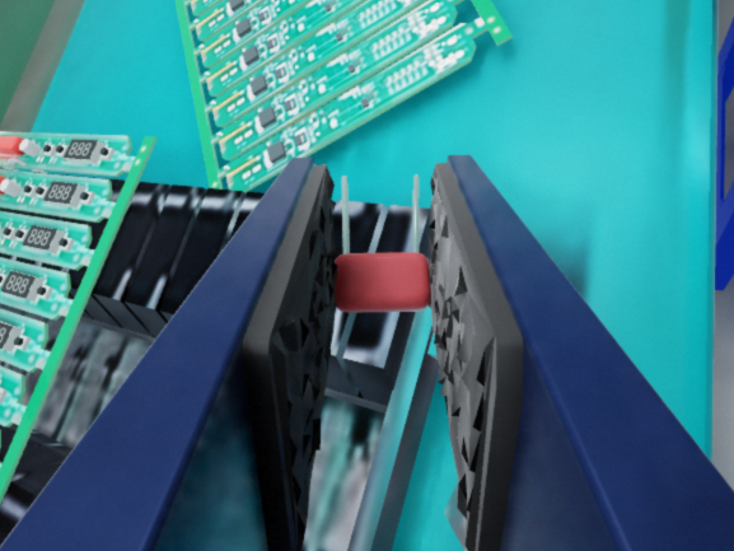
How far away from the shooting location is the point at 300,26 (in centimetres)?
21.0

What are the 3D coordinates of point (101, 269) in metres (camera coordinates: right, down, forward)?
(-0.084, -0.002, 0.174)

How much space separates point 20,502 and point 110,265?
0.072 m

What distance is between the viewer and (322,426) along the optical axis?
0.146m

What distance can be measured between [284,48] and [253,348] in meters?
0.194

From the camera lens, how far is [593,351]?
1.44 inches

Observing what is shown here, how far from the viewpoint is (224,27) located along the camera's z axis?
232 mm

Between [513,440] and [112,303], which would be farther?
[112,303]

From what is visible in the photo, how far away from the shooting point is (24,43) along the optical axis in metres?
0.335

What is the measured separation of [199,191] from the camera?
6.65 inches

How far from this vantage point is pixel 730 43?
2.272ft

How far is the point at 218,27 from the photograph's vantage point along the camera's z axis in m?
0.233

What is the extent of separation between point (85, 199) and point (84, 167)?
0.056ft

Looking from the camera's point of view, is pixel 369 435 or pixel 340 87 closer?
pixel 369 435

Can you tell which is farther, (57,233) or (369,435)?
(57,233)

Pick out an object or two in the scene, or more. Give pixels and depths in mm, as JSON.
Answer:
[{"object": "red capacitor", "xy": [384, 292], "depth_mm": 90}, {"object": "green circuit board panel", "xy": [0, 330], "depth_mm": 179}]

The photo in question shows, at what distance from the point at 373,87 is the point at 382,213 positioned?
6.6 cm

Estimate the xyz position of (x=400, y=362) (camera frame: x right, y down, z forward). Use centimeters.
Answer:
(0.8, 2.0, 12.9)
